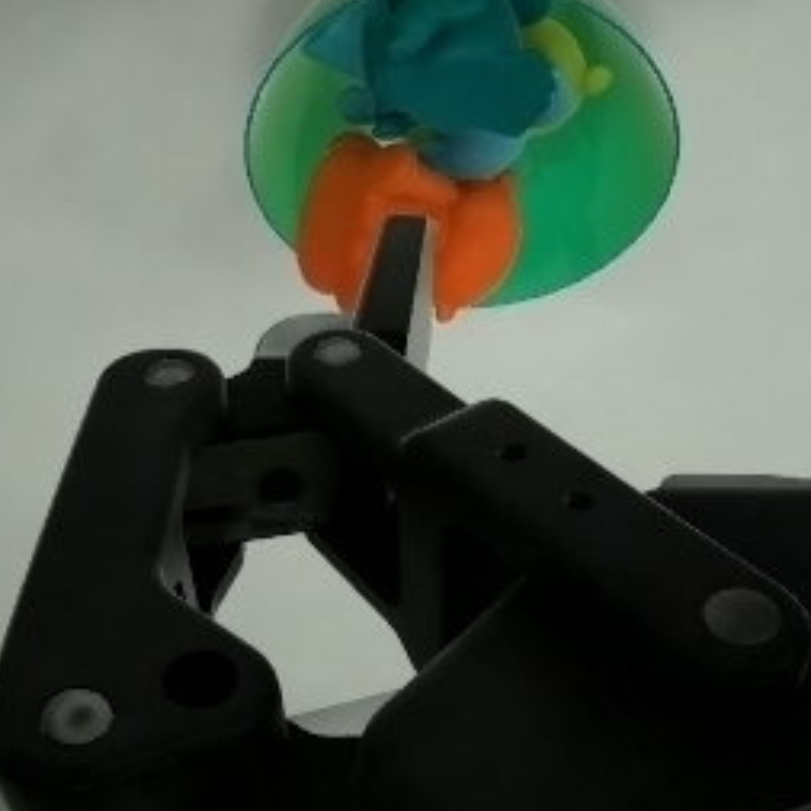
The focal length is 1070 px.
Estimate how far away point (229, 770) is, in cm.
7.2
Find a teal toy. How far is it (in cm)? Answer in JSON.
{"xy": [450, 27], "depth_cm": 31.2}
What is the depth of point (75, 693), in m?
0.071
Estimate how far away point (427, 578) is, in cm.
10.2
